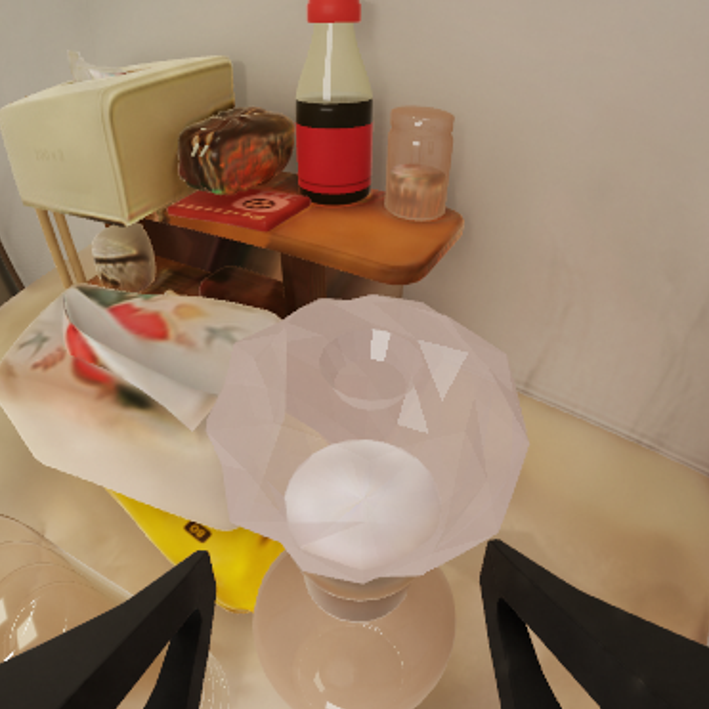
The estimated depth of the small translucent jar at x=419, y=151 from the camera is 0.266 m.
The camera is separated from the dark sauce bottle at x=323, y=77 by 0.256 m.
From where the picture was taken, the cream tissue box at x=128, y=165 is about 0.278 m away.
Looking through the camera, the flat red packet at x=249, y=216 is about 0.287 m away.
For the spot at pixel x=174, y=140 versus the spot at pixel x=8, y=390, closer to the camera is the spot at pixel x=8, y=390.
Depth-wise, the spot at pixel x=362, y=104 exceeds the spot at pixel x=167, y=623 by 0.198 m.
